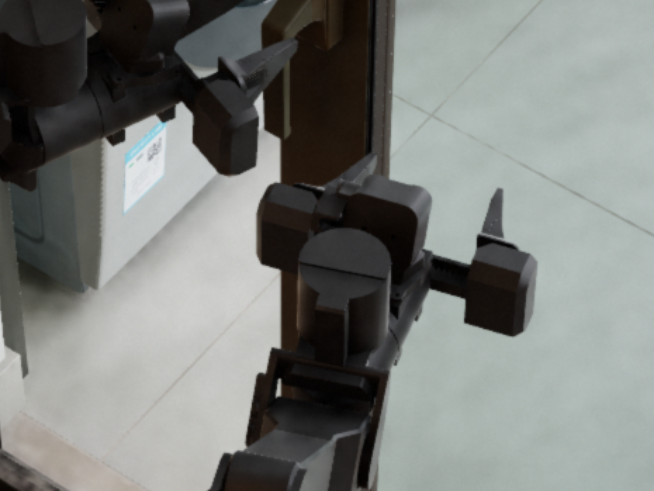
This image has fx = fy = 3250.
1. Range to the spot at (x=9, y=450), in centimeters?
Along the camera's viewing axis, the spot at (x=9, y=450) is 335 cm out.
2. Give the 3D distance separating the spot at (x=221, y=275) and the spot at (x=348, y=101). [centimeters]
The real-world distance between the spot at (x=221, y=275) and the spot at (x=348, y=101) is approximately 113 cm.
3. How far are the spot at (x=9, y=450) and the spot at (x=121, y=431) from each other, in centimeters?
The Euclidean distance from the spot at (x=9, y=450) to the spot at (x=121, y=431) measures 12 cm.
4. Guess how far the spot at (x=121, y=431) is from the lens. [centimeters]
From the lens, the spot at (x=121, y=431) is about 337 cm away.
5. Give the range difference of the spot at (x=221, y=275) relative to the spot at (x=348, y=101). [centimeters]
The depth gap between the spot at (x=348, y=101) and the farther spot at (x=221, y=275) is 111 cm.
